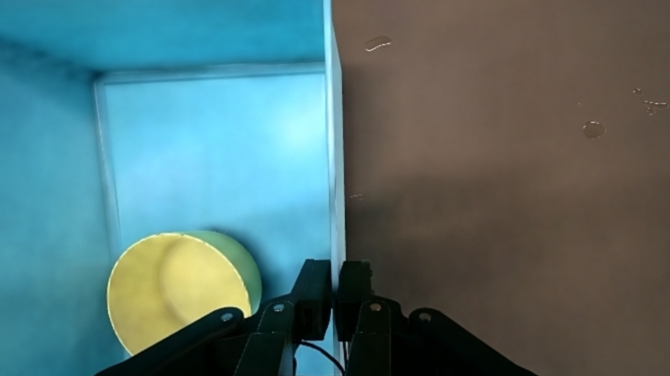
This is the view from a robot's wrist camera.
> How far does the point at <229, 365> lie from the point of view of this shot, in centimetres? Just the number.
10.5
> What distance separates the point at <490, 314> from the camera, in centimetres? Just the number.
25.5
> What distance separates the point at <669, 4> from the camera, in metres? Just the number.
0.203
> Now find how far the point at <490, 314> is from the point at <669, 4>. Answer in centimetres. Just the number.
28.8
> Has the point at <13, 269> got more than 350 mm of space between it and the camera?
no
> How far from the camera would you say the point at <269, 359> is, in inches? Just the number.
3.2
